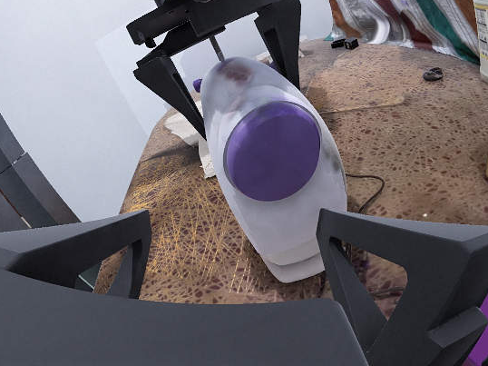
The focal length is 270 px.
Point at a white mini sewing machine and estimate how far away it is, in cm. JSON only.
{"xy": [269, 150], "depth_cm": 12.8}
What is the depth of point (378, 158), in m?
0.297
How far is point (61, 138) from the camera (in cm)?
136.9
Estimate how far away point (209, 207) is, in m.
0.371
